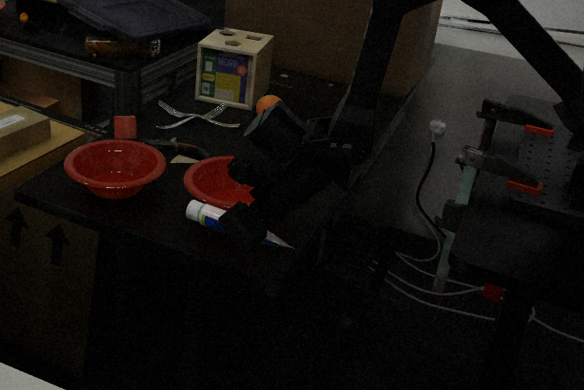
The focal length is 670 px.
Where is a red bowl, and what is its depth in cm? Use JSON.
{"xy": [105, 170], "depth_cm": 122.6}
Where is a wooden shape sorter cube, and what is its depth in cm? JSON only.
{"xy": [233, 79], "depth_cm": 151.3}
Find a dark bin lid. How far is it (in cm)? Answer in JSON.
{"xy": [90, 5], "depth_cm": 160.7}
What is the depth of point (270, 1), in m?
1.710
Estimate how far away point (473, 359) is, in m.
1.877
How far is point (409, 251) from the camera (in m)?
2.298
